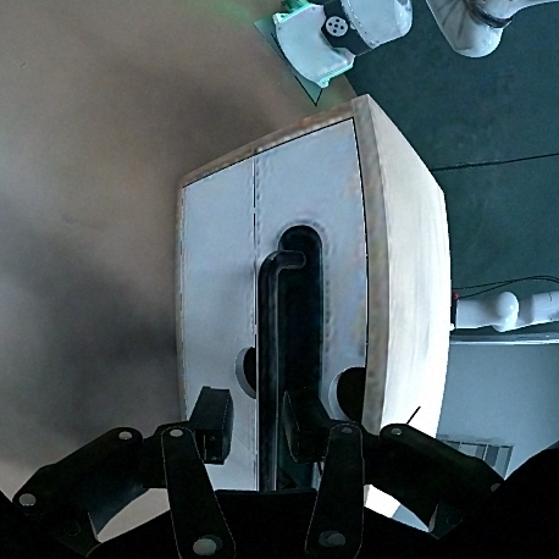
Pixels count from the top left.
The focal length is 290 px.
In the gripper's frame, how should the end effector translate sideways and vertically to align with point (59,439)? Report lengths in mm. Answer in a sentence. The in-plane displacement from the gripper axis to point (59,439) amounts to 173 millimetres left and 79 millimetres down.
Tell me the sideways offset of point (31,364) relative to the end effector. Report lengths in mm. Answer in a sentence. The TCP must translate sideways to align with point (31,364), by 182 millimetres left.
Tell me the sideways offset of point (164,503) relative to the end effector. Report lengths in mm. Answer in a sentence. The TCP must translate sideways to align with point (164,503), by 103 millimetres left.
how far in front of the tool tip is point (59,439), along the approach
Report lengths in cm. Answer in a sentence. The fingertips would draw even with point (59,439) after a forward move of 3.2 centimetres.
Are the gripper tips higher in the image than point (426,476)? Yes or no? Yes.
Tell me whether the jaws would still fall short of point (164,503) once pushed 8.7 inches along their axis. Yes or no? no
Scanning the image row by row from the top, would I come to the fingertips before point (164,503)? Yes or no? Yes.
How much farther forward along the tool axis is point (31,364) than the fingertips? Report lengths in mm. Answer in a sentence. In the pointing direction, the distance still to close between the jaws and point (31,364) is 25 millimetres.
